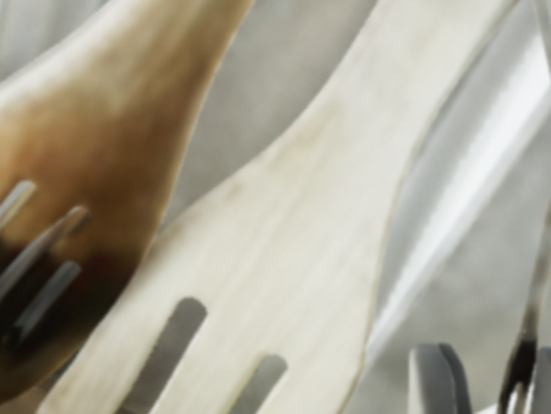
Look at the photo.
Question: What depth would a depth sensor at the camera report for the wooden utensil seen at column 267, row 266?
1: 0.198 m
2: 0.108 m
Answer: 1

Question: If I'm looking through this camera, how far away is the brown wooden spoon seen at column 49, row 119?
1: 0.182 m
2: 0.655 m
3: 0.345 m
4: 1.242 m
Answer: 1

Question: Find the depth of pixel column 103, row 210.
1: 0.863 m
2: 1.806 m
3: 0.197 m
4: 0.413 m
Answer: 3

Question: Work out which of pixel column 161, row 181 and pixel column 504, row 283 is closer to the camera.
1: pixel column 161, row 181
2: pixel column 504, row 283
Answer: 1

